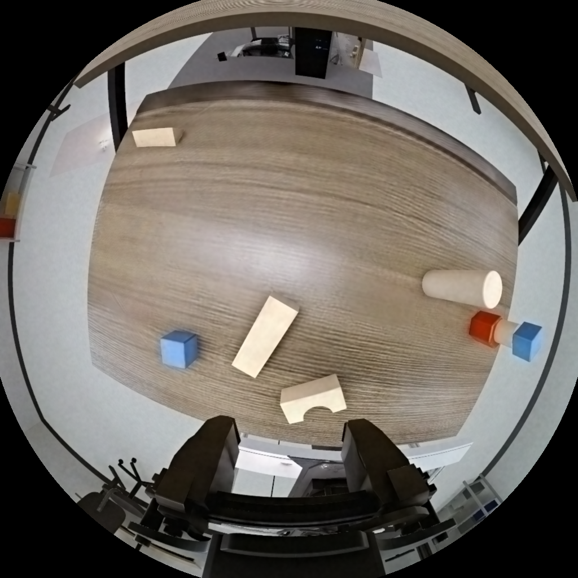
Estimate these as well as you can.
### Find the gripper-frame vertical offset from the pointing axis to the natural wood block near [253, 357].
down 1.4 cm

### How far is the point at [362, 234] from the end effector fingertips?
roughly 17.8 cm

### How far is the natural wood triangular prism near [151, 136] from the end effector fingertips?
roughly 32.2 cm

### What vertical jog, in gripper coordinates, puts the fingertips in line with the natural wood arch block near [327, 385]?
down 3.9 cm

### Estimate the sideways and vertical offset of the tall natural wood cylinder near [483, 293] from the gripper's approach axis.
right 14.0 cm and up 6.2 cm

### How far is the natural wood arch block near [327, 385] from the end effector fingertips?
roughly 11.3 cm

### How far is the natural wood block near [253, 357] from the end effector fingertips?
roughly 12.1 cm

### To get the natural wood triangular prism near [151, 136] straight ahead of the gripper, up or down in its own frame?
up

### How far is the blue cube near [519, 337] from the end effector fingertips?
roughly 23.9 cm

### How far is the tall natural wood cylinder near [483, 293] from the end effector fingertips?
roughly 15.6 cm

